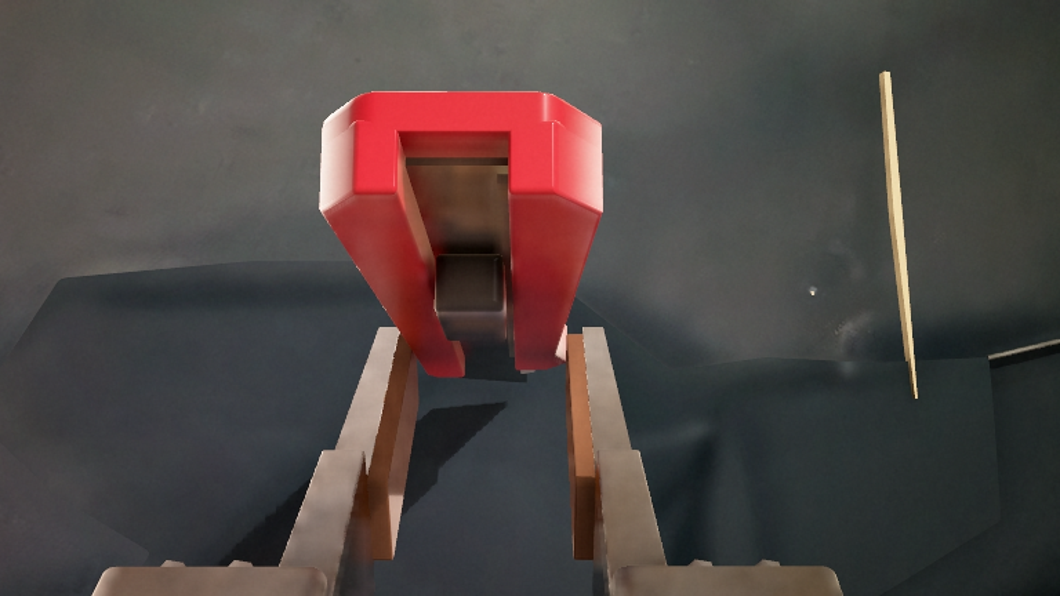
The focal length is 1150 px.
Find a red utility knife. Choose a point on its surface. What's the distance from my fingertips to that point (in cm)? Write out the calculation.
Where the fingertips would meet: pixel (491, 368), depth ≈ 21.3 cm
Red utility knife: pixel (485, 242), depth ≈ 14.8 cm
Ahead = object depth − fingertip depth = 14.8 − 21.3 = -6.5 cm
Right of the fingertips ≈ 0.1 cm
Down from the fingertips ≈ -2.0 cm
Total distance = √(ahead² + right² + down²) = √((-6.5)² + 0.1² + (-2.0)²) = 6.8 cm
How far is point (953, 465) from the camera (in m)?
0.324
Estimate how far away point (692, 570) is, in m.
0.134
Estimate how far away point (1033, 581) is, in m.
0.330
